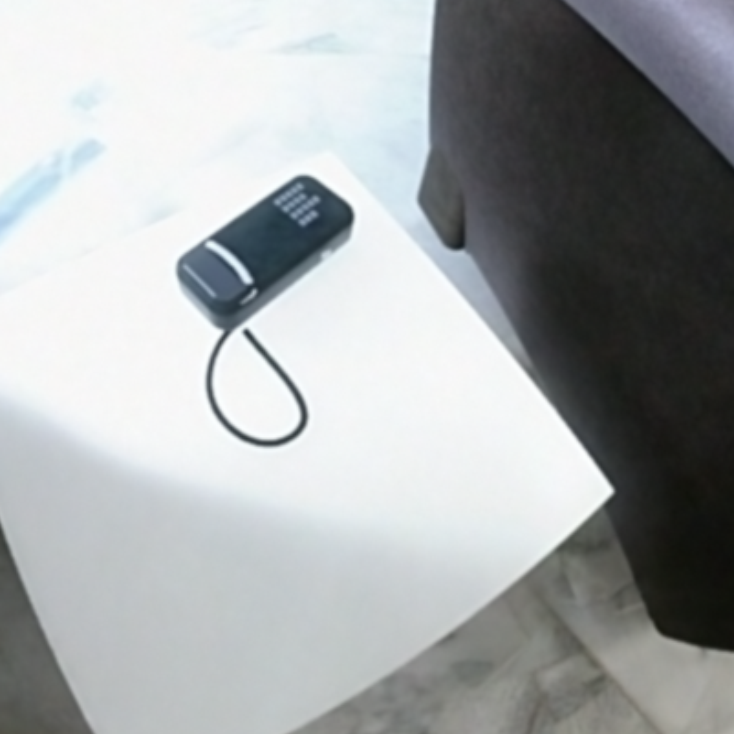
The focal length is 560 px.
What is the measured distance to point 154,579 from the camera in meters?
0.28

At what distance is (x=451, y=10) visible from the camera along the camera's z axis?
0.51m

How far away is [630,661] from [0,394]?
2.505ft

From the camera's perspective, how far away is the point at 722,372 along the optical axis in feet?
1.20

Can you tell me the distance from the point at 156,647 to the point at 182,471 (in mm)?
104

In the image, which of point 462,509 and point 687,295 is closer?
point 462,509

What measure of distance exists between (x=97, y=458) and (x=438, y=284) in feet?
0.84

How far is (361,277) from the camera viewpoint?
0.39 meters

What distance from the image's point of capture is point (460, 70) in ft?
1.80

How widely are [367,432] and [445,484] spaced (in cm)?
5.7

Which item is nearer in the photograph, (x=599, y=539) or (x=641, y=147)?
(x=641, y=147)

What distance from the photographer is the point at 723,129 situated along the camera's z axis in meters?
0.29

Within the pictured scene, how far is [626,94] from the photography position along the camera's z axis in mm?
369

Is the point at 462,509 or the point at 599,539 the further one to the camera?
the point at 599,539

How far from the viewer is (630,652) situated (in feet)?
2.06

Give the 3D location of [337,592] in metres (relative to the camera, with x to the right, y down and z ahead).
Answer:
(-0.012, 0.125, 0.297)

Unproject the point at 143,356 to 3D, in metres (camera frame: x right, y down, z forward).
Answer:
(-0.142, -0.006, 0.340)
